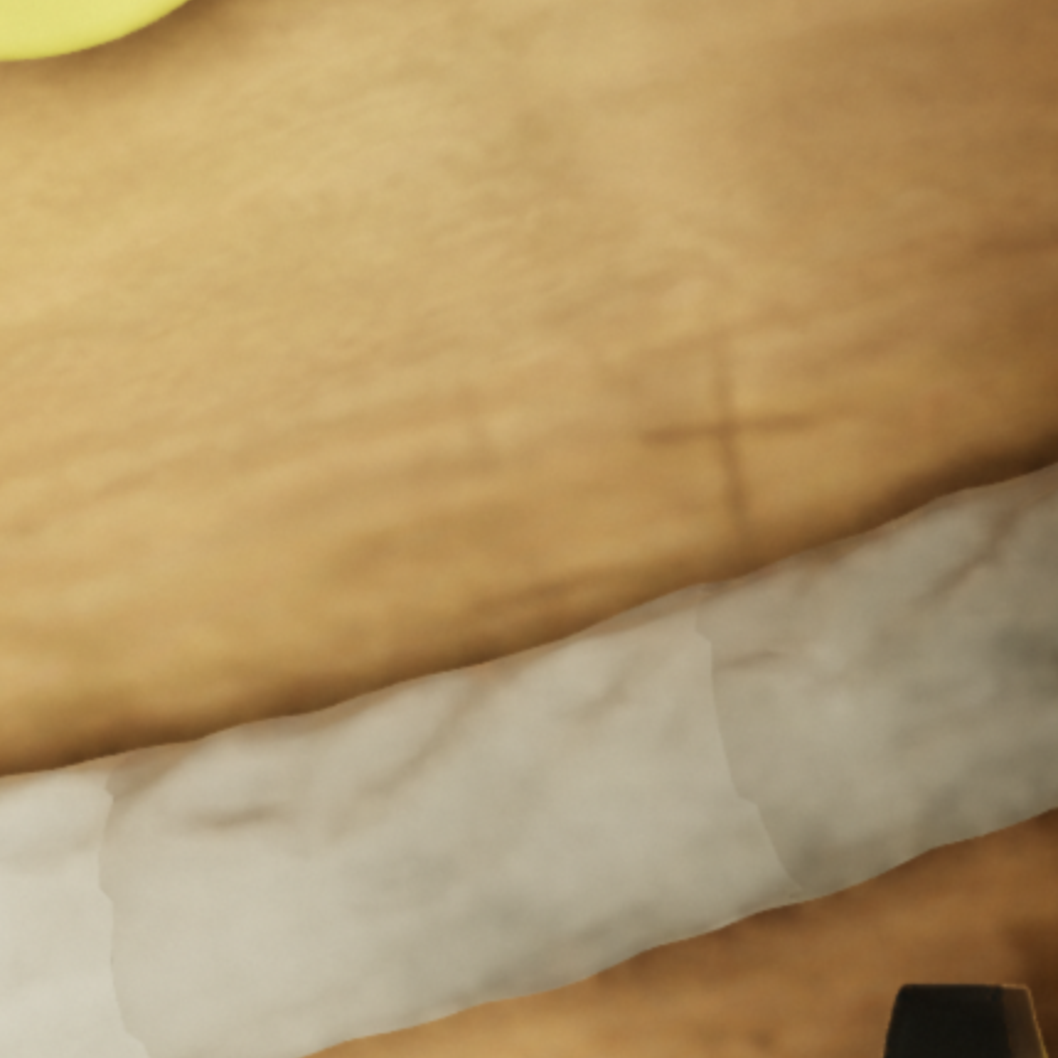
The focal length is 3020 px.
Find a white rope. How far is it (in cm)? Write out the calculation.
Location: (1000, 643)
Endpoints: (772, 564), (853, 885)
Apparent size = √((853 - 772)² + (885 - 564)²) = 331 px
Actual size ≈ 1.8 cm
Depth = focal length · actual size / apparent size = 3020 · 1.8 / 331 = 16.4 cm
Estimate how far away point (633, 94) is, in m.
0.165
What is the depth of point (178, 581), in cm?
17.4
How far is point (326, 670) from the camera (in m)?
0.175
